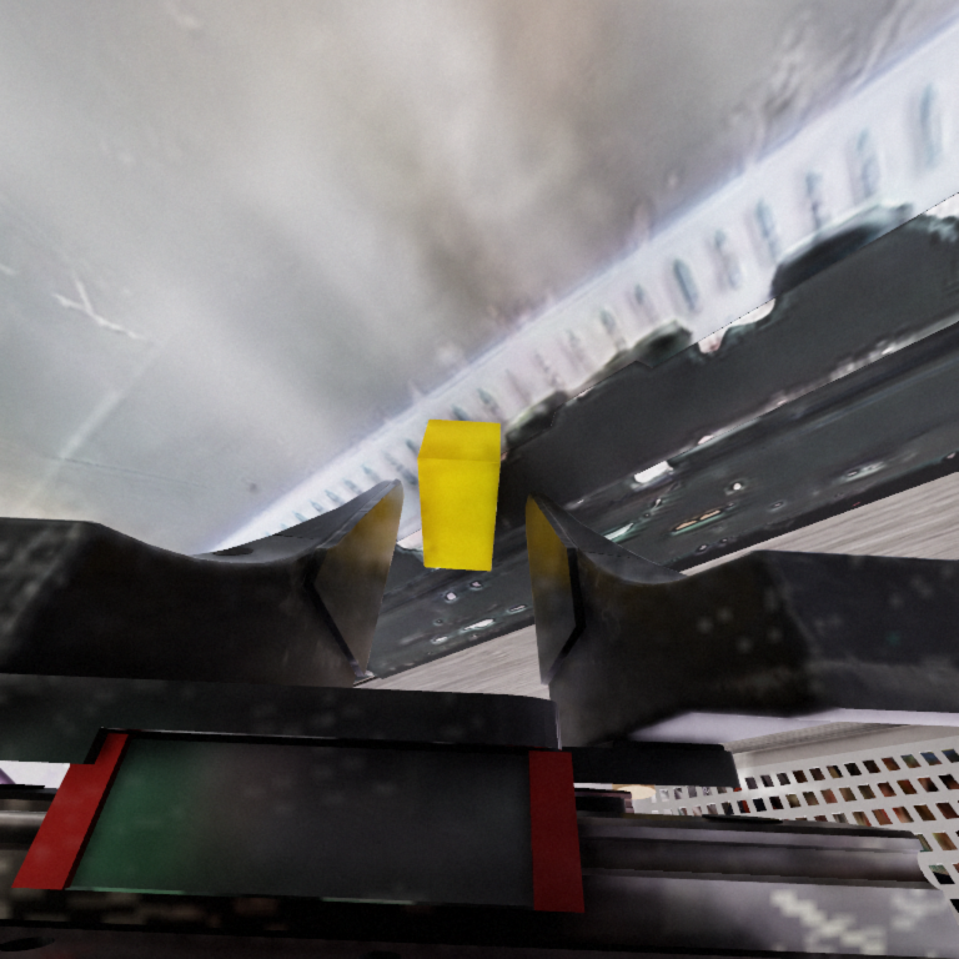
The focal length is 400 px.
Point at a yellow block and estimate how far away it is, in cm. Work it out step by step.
Position in the image: (446, 520)
Edge pixels: (453, 567), (461, 421)
Apparent size = sqrt((461 - 453)^2 + (567 - 421)^2) = 146 px
Actual size ≈ 5.4 cm
Depth = focal length * actual size / apparent size = 400 * 5.4 / 146 = 14.8 cm
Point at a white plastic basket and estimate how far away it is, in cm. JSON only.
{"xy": [840, 751], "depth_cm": 28.0}
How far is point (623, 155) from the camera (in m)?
0.097
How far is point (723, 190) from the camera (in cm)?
10.0
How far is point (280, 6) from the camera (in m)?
0.085
